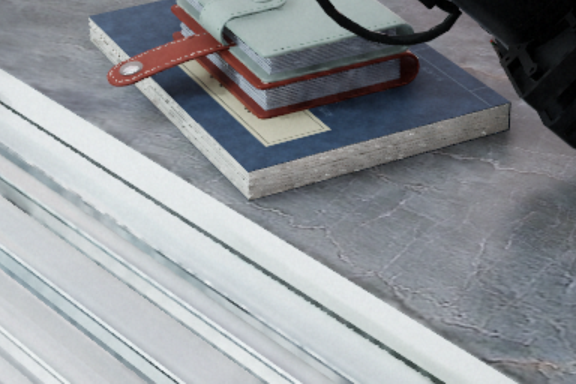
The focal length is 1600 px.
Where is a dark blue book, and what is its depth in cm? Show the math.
Position in the image: (345, 146)
Edge pixels: (181, 133), (509, 109)
Span in pixels = sqrt((509 - 181)^2 + (133 - 109)^2) = 329 px
True span: about 14.4 cm
Depth = focal length * true span / span in pixels = 1600 * 14.4 / 329 = 70.0 cm
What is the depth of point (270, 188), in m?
0.659
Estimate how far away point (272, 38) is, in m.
0.691
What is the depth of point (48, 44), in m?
0.799
